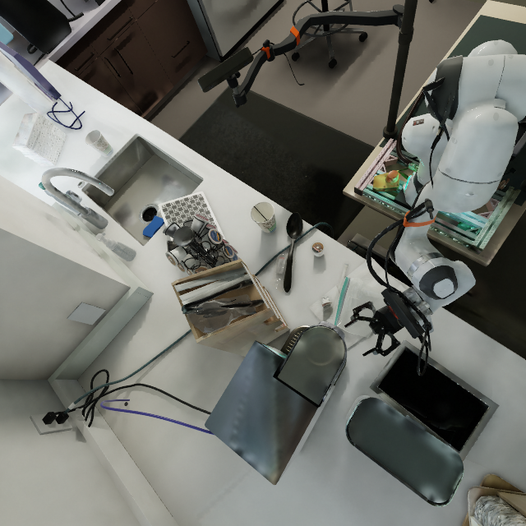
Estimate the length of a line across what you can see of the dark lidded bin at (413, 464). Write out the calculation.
True span ≈ 12.8 cm
Opposite edges: (387, 471), (422, 425)
Span in the image = sqrt((422 - 387)^2 + (471 - 425)^2) = 58 px
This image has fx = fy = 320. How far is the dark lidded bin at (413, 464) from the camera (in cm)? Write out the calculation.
Distance from the camera = focal length * true span / span in the image = 320 * 12.8 / 58 = 70.6 cm
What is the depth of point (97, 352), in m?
1.208
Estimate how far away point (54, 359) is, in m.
1.096
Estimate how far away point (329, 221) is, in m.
2.131
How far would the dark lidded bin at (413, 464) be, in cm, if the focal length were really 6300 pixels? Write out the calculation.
Distance from the camera = focal length * true span / span in the image = 6300 * 12.8 / 58 = 1390.3 cm
